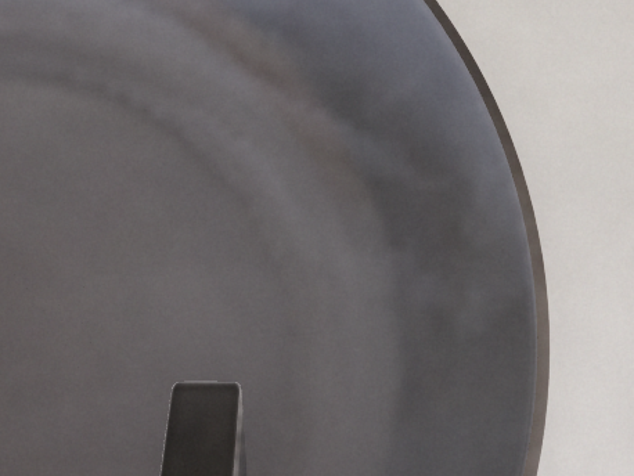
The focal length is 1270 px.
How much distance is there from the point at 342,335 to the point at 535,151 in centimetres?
8.4

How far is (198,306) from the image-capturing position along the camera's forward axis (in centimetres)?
25.0

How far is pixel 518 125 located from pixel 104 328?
115 mm

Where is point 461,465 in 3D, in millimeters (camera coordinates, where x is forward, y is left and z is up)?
(218, -25, -39)

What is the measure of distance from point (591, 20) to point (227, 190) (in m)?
0.111

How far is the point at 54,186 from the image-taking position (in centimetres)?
25.6

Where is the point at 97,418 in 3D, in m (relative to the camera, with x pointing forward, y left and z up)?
(0.244, 0.042, -0.035)

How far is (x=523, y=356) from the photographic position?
0.681 feet

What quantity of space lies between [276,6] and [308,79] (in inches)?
0.60

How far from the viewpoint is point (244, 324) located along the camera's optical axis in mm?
249

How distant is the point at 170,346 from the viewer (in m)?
0.248

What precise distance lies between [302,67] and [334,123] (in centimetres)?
1.3

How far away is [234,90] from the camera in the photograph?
258 millimetres

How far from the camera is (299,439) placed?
0.243 meters

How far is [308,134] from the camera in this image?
0.253m

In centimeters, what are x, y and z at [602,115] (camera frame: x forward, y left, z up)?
(30.6, -6.9, 2.9)

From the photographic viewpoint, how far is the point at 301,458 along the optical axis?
9.51 inches

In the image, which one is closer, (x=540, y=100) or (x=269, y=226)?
(x=269, y=226)

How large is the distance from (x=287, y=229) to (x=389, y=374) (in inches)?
1.44
